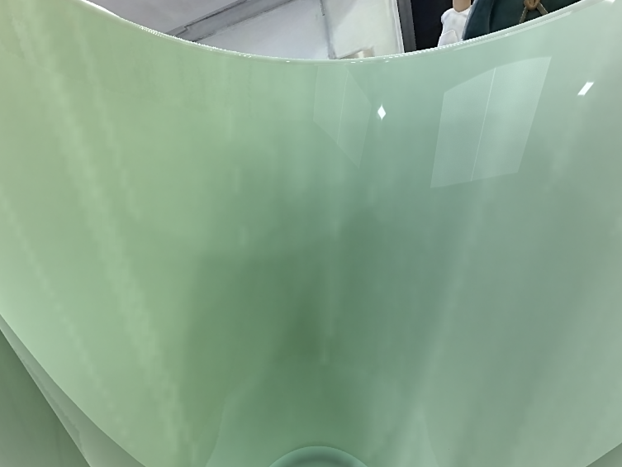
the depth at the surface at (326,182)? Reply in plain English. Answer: It's about 3.2 inches away.
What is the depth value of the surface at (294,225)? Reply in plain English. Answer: Looks like 3.4 inches.
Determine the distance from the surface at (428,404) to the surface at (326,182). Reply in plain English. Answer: Roughly 3.0 inches in a straight line.
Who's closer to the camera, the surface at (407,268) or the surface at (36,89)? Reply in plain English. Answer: That would be the surface at (36,89).
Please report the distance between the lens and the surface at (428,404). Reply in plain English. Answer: Maybe 3.1 inches.
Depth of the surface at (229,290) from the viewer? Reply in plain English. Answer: Its depth is about 3.1 inches.
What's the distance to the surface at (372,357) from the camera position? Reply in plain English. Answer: Estimated at 3.7 inches.
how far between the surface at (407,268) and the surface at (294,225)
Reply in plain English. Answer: Roughly 1.5 inches in a straight line.
